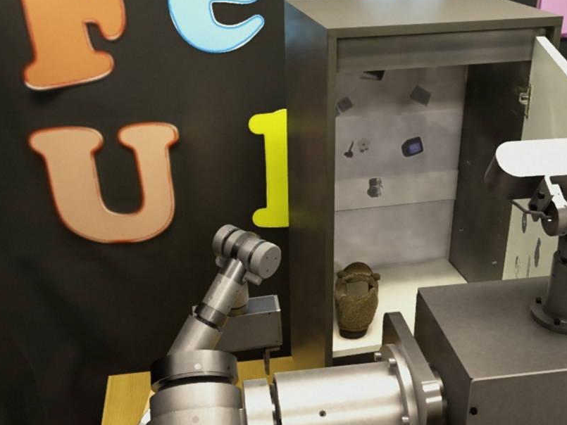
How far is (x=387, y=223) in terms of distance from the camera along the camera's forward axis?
159.7 centimetres

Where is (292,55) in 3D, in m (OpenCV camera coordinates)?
(0.018, -0.296, 1.334)

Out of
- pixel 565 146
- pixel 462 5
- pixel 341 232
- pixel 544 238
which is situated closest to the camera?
pixel 565 146

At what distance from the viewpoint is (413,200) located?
1.579 m

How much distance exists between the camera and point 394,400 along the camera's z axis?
70.4cm

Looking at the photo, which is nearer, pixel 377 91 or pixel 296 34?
pixel 296 34

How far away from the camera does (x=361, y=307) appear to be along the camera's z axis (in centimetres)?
135.3

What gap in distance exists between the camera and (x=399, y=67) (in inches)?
45.05

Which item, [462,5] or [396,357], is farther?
[462,5]

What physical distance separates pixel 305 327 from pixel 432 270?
0.348m

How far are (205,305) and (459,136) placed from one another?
2.437 feet

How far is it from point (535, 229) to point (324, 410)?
0.545 meters

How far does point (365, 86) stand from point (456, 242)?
43.3cm

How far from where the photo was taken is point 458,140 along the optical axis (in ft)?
5.044

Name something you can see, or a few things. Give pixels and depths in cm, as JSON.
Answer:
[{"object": "brown fuzzy slipper", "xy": [358, 282], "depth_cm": 154.9}]

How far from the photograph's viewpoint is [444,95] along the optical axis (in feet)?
4.891

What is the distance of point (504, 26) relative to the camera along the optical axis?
113.0cm

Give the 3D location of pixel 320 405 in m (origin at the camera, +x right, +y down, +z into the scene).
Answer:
(0.037, 0.193, 0.697)
